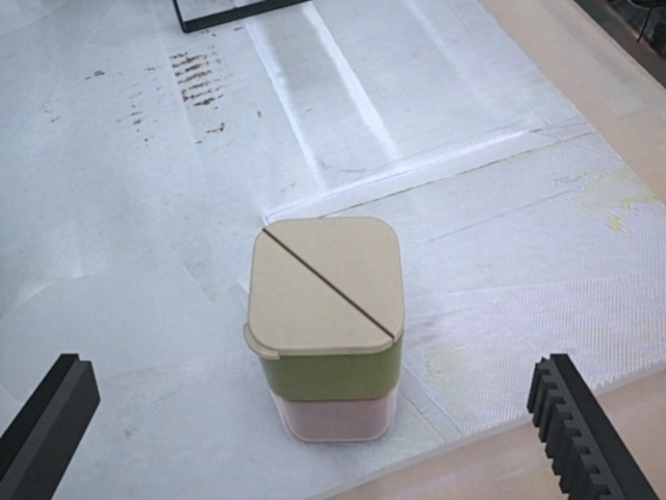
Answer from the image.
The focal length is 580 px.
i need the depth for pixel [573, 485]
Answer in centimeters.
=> The camera is 9.9 cm from pixel [573, 485].
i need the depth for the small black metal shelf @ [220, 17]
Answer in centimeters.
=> The camera is 52.3 cm from the small black metal shelf @ [220, 17].
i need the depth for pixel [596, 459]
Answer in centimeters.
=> The camera is 9.6 cm from pixel [596, 459].
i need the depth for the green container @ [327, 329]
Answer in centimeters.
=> The camera is 21.1 cm from the green container @ [327, 329].
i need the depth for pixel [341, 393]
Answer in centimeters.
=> The camera is 24.3 cm from pixel [341, 393].
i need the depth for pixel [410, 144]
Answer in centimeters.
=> The camera is 43.1 cm from pixel [410, 144].
